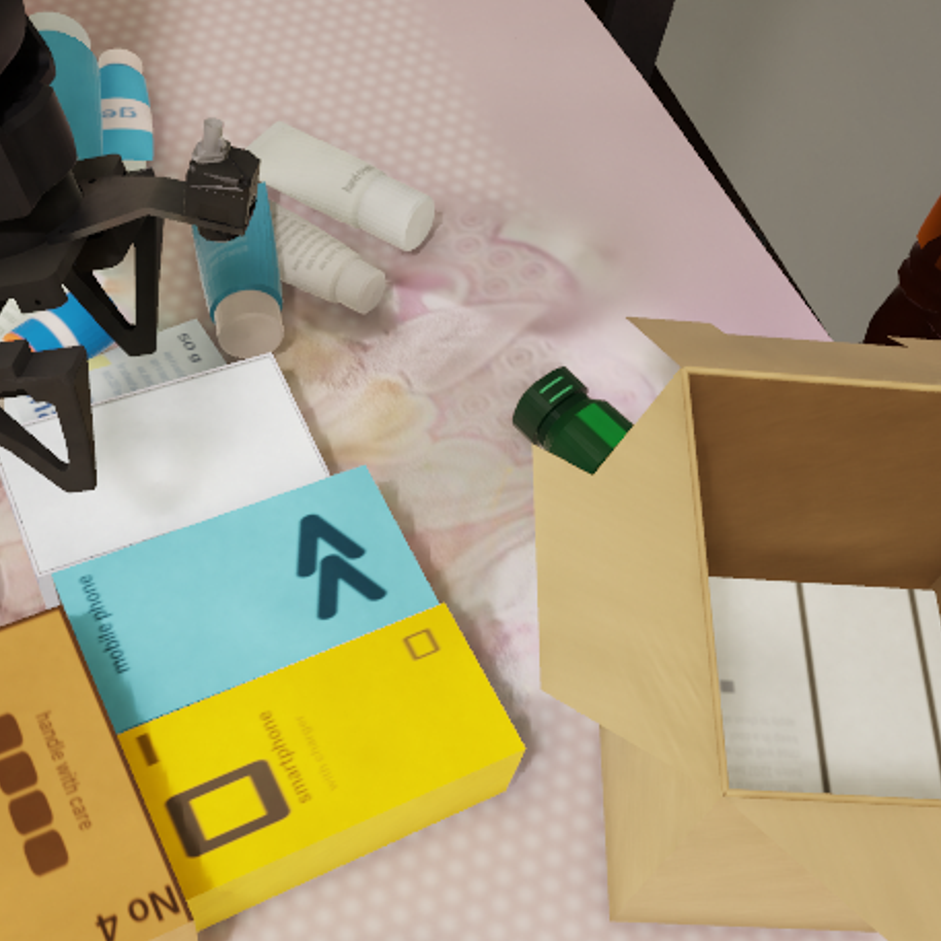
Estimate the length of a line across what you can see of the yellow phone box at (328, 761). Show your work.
True size ~ 10.0 cm
Edges: (289, 665), (366, 854)
Size in the image = sqrt((366 - 289)**2 + (854 - 665)**2) = 204 px
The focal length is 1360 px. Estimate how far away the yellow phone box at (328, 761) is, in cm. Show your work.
Distance from the camera = focal length * true size / size in the image = 1360 * 10.0 / 204 = 66.7 cm
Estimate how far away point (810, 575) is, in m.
0.76
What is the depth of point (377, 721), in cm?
63.9
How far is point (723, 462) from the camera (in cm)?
65.8
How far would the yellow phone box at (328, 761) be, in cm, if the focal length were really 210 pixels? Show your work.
Distance from the camera = focal length * true size / size in the image = 210 * 10.0 / 204 = 10.3 cm
